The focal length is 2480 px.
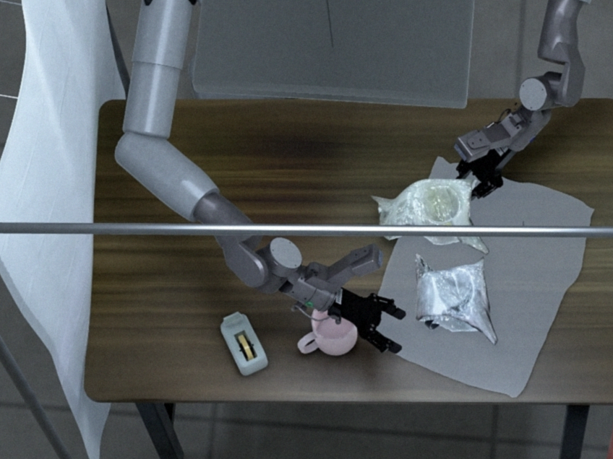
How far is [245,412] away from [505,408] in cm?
55.7

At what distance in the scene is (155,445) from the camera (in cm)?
509.4

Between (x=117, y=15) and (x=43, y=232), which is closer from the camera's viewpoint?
(x=43, y=232)

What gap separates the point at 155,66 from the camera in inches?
170.44

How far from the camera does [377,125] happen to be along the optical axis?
15.482 ft

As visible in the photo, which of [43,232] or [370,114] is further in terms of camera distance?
[370,114]

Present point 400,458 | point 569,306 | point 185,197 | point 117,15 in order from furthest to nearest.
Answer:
point 117,15 > point 400,458 > point 569,306 > point 185,197

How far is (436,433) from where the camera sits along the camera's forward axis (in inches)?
207.67

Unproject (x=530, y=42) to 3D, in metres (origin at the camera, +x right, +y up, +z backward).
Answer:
(0.503, 0.420, -5.569)

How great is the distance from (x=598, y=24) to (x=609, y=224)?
41.62 inches

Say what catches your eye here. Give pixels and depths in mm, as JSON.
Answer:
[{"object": "white tape dispenser", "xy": [245, 351], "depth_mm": 4530}]

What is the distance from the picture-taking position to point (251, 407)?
17.449ft

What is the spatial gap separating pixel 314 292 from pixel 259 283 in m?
0.104

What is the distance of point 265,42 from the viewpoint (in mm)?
2895

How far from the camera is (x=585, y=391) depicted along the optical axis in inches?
177.84

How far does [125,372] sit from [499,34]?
144.6 centimetres

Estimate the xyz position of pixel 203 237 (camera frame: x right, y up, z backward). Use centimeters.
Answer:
(-19.4, -1.4, -466.3)

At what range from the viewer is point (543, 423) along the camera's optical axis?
5269 mm
